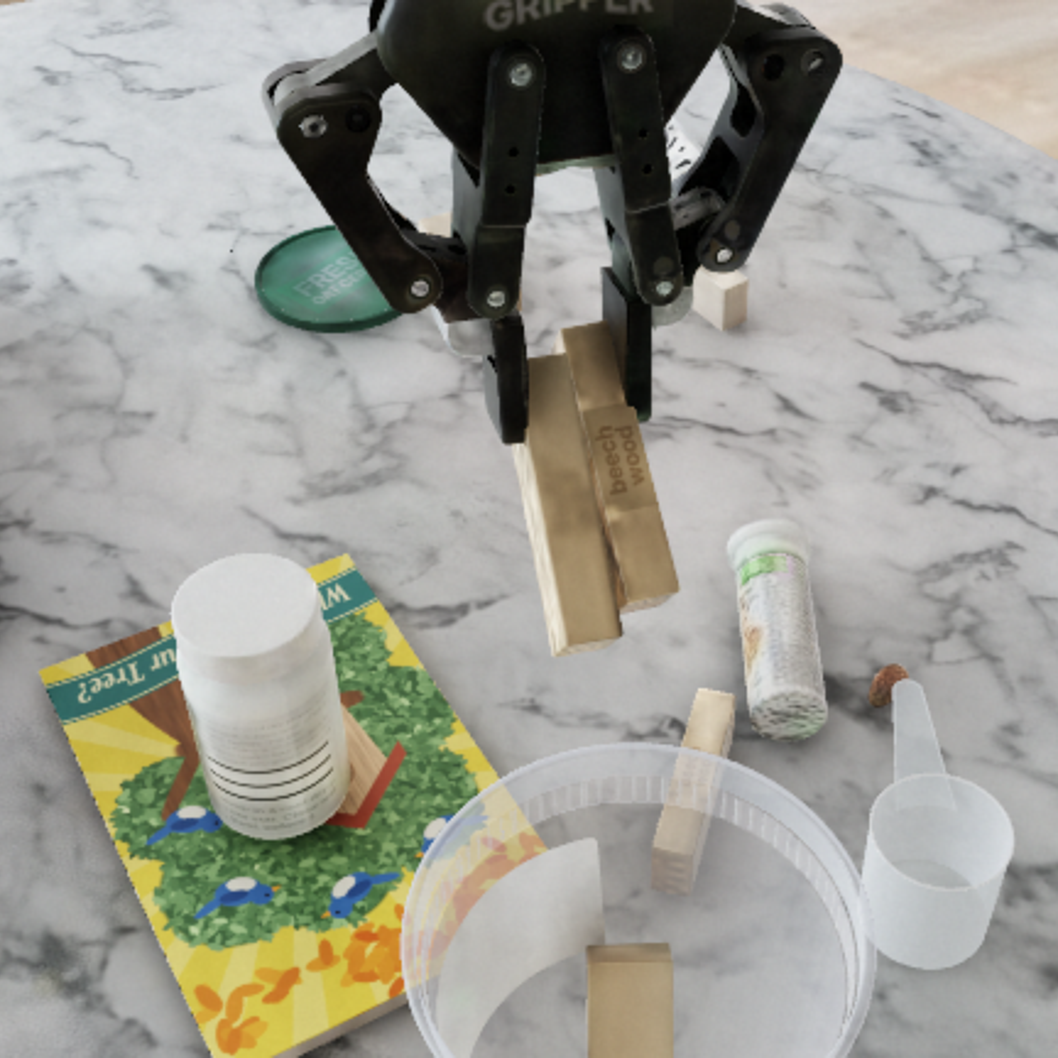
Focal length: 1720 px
the small tube located at (777,652) breadth: 2.8 centimeters
physical length of the small tube located at (777,652): 7.6 centimeters
camera-to-white jar located at (275,772) distance: 57.1 centimeters
